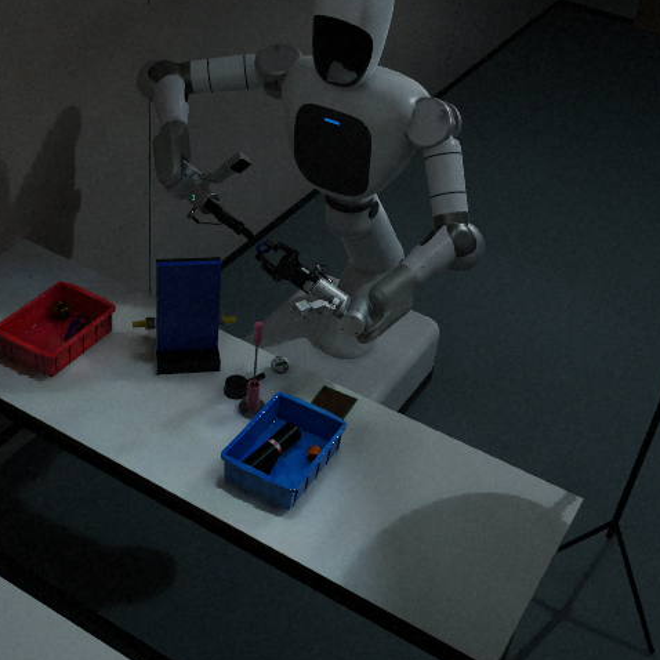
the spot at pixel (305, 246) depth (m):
4.0
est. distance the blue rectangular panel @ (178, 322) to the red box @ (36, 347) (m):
0.4
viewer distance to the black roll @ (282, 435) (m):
2.2
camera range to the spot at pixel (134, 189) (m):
3.1
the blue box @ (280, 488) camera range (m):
2.0
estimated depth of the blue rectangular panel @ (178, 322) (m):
2.3
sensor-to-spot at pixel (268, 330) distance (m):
3.1
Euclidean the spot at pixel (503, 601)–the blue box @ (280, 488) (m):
0.5
